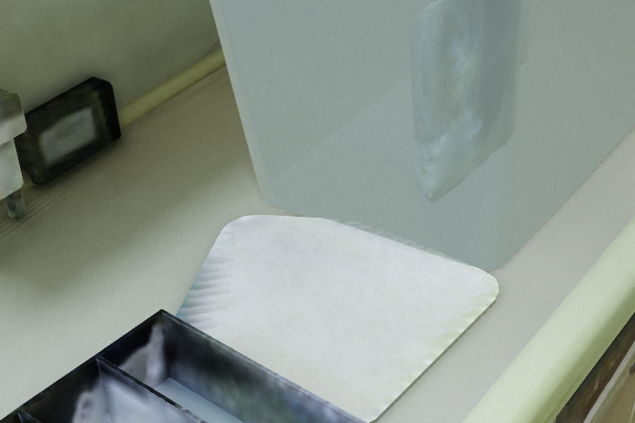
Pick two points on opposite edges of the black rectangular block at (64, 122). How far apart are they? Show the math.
True span ~ 6.5 cm
Endpoints: (50, 100), (87, 158)
Apparent span = sqrt((87 - 50)**2 + (158 - 100)**2) = 69 px
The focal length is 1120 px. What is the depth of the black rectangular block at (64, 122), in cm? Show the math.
Depth = focal length * true span / apparent span = 1120 * 6.5 / 69 = 105.5 cm
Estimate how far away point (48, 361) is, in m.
0.81
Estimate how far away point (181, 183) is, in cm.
99.5
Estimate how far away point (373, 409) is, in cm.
72.9
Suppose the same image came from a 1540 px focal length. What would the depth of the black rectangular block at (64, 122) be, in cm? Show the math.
Depth = focal length * true span / apparent span = 1540 * 6.5 / 69 = 145.1 cm
